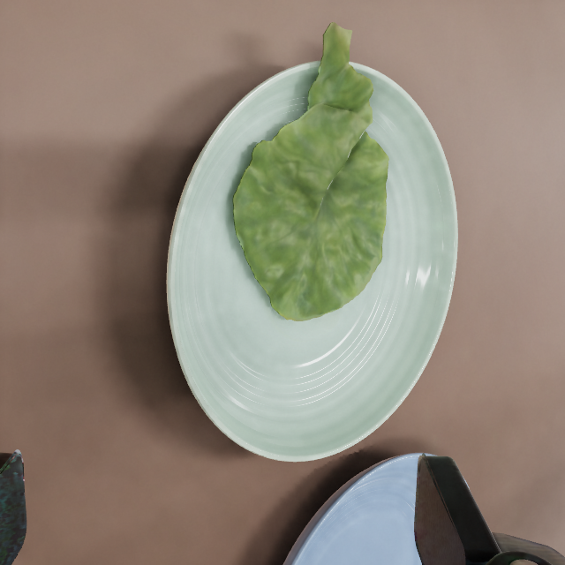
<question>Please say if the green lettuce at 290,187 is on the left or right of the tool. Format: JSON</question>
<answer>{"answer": "right"}</answer>
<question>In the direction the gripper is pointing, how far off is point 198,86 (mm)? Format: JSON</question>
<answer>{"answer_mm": 171}</answer>
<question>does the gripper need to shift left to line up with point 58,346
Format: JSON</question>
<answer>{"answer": true}</answer>
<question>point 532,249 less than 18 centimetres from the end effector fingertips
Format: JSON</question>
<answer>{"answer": false}</answer>
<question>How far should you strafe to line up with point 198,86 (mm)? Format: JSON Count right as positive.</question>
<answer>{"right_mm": -22}</answer>
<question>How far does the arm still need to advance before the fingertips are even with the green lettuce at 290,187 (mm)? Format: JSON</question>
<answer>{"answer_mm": 191}</answer>
